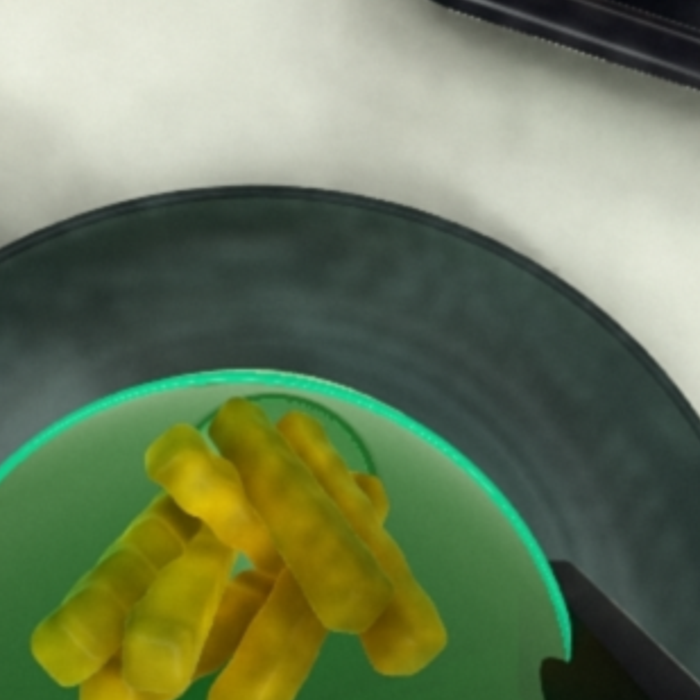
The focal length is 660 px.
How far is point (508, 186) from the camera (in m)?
0.186
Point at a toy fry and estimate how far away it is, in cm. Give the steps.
Location: (279, 655)
Edges: (242, 641), (308, 675)
Span in pixels = √((308 − 242)² + (675 − 641)²) = 74 px
True span ≈ 1.3 cm
Distance = focal length × true span / span in pixels = 660 × 1.3 / 74 = 11.6 cm
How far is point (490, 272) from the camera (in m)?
0.160
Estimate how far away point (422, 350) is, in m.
0.180
